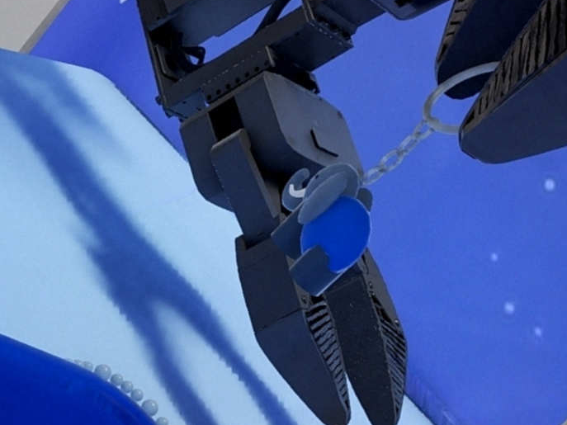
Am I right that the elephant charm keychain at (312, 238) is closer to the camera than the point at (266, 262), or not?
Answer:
Yep.
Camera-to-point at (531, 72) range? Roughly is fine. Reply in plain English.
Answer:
The scene depth at the point at (531, 72) is 25 centimetres.
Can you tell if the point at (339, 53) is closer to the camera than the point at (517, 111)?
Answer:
Nope.
